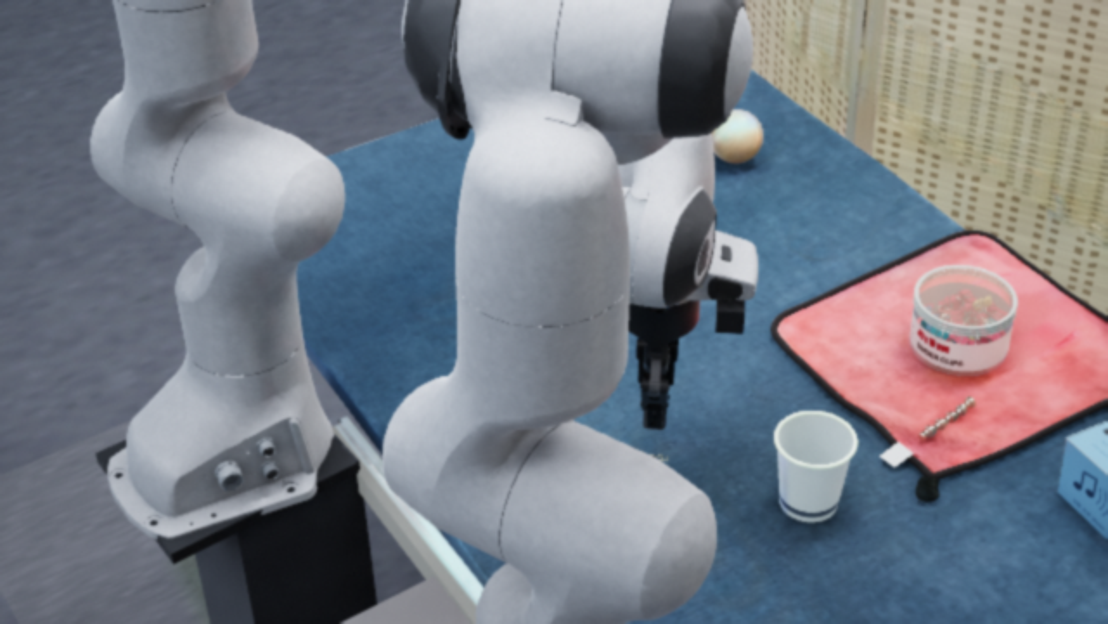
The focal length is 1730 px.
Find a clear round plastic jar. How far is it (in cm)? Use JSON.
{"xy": [925, 338], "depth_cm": 180.1}
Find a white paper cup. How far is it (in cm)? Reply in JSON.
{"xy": [830, 441], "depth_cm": 166.1}
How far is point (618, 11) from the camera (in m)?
1.02
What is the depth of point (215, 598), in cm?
186.9
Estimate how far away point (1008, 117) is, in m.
2.59
